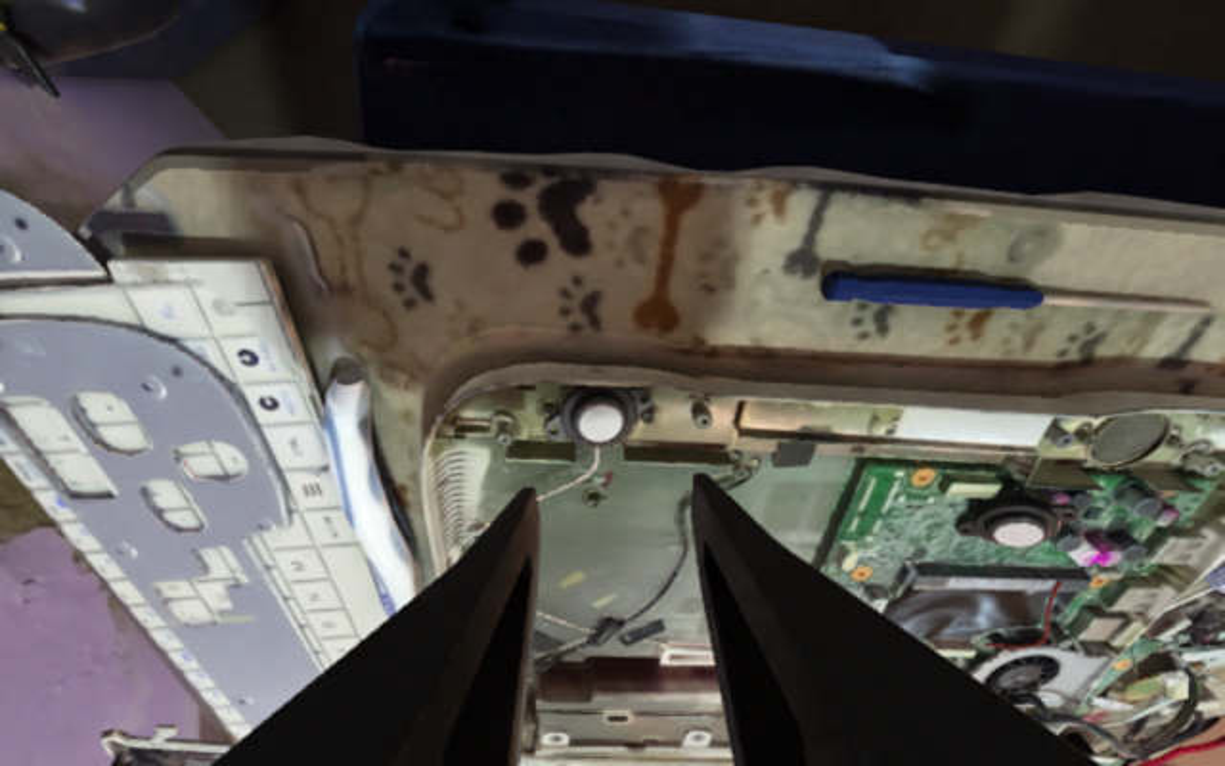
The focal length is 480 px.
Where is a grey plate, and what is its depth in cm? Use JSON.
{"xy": [175, 399], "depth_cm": 13.3}
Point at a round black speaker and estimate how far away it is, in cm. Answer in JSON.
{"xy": [1007, 529], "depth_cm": 15.3}
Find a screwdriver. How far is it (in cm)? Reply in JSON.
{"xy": [904, 286], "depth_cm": 12.6}
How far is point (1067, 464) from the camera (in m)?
0.16
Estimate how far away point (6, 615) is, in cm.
33.7
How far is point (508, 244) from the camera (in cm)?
12.6
